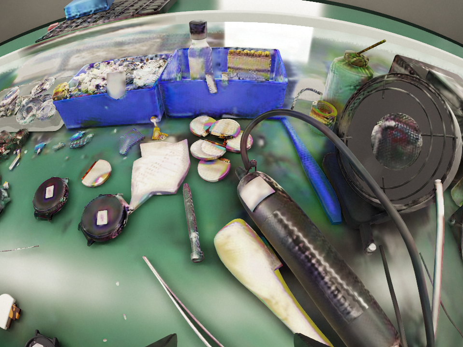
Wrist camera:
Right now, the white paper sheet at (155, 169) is 18 cm from the gripper tips.
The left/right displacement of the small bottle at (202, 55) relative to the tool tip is 3 cm to the left.
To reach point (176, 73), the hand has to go left.
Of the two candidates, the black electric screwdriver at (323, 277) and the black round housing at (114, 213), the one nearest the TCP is the black electric screwdriver.
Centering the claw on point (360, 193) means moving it 11 cm to the right and 7 cm up.
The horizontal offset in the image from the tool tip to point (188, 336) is 3 cm to the left.
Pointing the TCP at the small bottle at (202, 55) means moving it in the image up.
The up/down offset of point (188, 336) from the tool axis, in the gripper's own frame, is 3 cm down.
